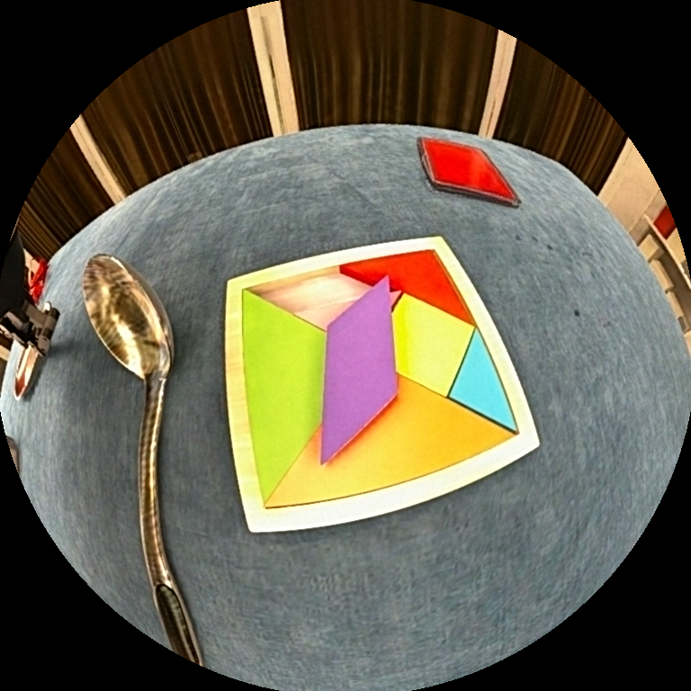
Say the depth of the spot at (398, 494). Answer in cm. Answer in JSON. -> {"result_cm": 7.0}
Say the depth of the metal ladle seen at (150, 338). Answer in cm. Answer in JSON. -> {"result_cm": 10.2}
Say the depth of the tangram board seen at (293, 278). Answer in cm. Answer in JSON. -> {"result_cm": 11.3}
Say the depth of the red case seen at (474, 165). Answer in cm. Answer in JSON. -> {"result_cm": 16.7}
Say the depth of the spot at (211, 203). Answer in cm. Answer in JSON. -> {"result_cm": 16.8}
